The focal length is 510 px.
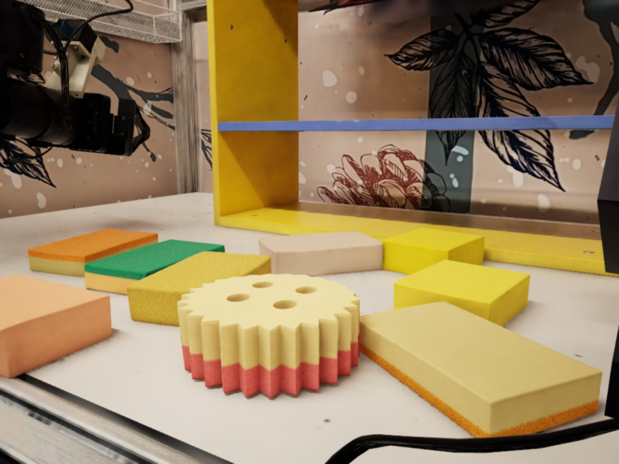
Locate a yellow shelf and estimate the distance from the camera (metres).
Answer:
(250, 84), 0.746 metres

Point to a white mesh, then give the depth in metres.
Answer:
[101, 30], 0.930 metres

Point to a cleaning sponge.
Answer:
(447, 362)

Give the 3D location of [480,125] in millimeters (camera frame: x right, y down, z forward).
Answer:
(171, -106, 514)

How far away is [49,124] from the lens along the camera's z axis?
1.765 feet

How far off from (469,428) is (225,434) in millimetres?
109

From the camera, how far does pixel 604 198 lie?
8.1 centimetres

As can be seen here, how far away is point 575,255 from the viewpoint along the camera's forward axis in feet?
1.632

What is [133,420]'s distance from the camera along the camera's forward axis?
0.240 m

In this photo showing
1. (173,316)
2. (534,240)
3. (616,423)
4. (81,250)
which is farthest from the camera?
(534,240)

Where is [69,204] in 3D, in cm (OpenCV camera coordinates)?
(-45.1, -5.2, 96.4)

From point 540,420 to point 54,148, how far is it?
3.051ft

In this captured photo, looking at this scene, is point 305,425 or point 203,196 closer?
point 305,425

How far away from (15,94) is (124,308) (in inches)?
10.01

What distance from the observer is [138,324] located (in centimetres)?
35.9

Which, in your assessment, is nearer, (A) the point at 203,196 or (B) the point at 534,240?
(B) the point at 534,240

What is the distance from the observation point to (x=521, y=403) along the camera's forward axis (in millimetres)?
221

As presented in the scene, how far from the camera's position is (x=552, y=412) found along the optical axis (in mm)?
231

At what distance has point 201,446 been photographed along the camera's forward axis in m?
0.220

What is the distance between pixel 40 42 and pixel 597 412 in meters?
0.556
